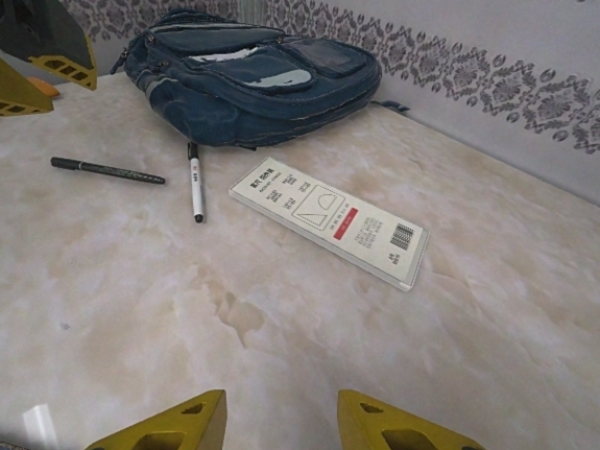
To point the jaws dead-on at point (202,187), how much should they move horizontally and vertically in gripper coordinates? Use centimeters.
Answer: 8.9 cm to the left; 5.2 cm up.
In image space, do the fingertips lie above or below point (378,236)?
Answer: Below.
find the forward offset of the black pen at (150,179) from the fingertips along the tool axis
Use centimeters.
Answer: 21.2 cm.
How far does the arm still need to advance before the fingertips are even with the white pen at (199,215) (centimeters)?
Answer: 17.5 cm.
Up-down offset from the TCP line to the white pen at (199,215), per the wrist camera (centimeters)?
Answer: 2.8 cm up.
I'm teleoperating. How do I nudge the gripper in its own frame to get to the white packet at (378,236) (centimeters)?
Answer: 9.7 cm to the right; 0.9 cm up; 16.8 cm forward.
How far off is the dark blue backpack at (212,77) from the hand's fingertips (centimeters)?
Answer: 32.8 cm.
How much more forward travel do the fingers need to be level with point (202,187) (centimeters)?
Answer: 22.0 cm.
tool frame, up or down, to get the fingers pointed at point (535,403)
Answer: Down.
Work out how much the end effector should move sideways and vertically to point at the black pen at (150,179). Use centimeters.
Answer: 14.4 cm to the left; 6.2 cm up.
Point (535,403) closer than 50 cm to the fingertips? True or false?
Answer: True.
